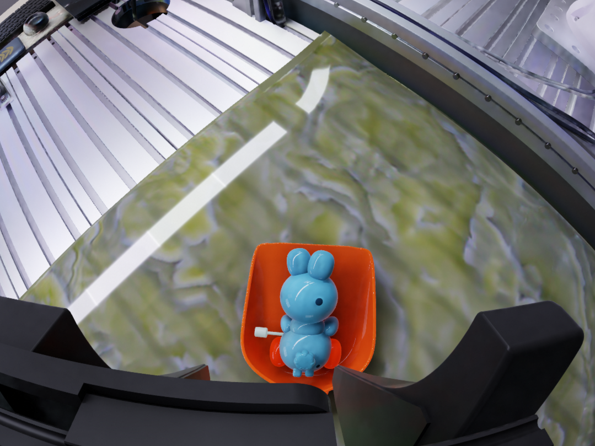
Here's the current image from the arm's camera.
> Need to know: does aligning with the spot at pixel 31,208 require a leftward move of the jaws? True or false?
true
> State whether the blue toy rabbit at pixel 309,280 appears left or right of the gripper. Answer in a sentence.
Measured against the claw, the blue toy rabbit lies right.
> How big is the gap between the gripper tips and the spot at pixel 257,295 in inches? Answer in a sentence.
The spot at pixel 257,295 sits 4.6 inches from the gripper's fingertips.
> In the direction the gripper is pointing, how far off is the spot at pixel 31,208 in inches? Answer in a sentence.
The along-axis distance from the fingertips to the spot at pixel 31,208 works out to 7.8 inches.
> How far forward along the gripper's axis does the blue toy rabbit sit relative to the gripper's fingertips in inches? Answer in a sentence.
Moving straight along its axis, the tool tip reaches the level of the blue toy rabbit after 3.2 inches.
